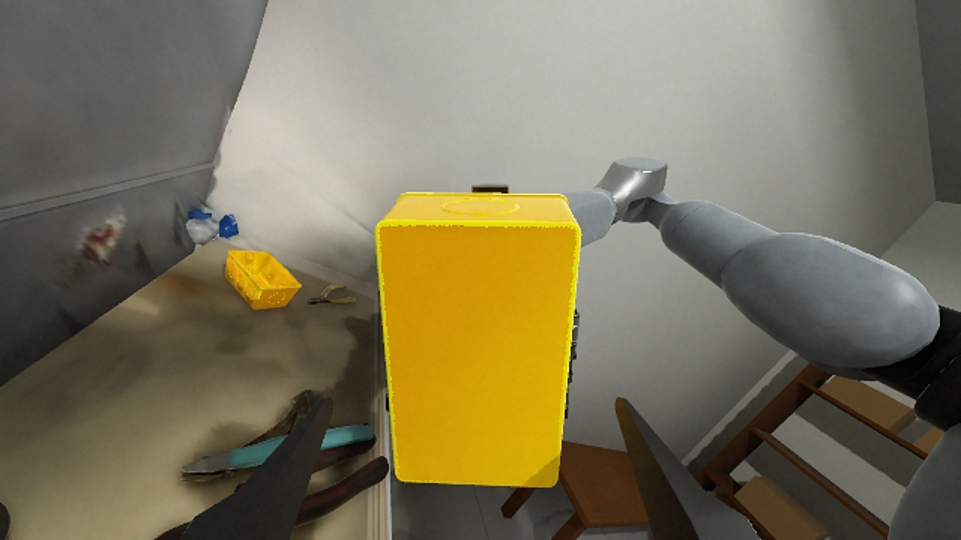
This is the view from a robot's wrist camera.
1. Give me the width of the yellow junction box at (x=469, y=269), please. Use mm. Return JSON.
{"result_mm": 56}
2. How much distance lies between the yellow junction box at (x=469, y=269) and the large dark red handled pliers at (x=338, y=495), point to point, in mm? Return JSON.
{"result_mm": 337}
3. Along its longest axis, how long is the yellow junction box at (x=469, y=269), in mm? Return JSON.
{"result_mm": 101}
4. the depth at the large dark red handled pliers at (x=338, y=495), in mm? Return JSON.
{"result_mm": 294}
